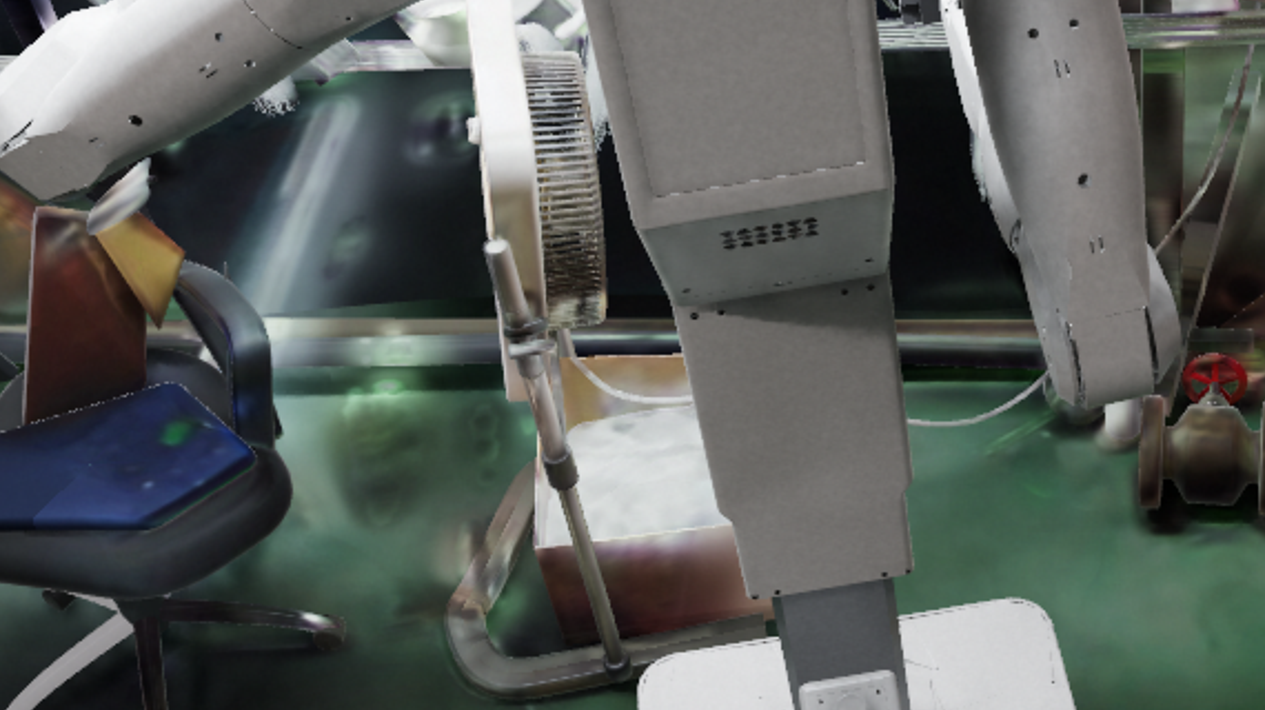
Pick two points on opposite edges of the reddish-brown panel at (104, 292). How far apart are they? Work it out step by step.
Real size ≈ 18.0 cm
Edges: (29, 288), (170, 296)
Size in pixels = sqrt((170 - 29)^2 + (296 - 288)^2) = 141 px
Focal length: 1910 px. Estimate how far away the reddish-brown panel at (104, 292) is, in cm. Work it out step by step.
Distance = focal length * real size / size in pixels = 1910 * 18.0 / 141 = 243.8 cm
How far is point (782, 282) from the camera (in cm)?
156.2
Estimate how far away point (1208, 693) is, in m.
2.45
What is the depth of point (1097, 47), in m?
1.39
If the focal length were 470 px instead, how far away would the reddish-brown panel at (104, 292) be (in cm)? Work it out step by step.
Distance = focal length * real size / size in pixels = 470 * 18.0 / 141 = 60.0 cm
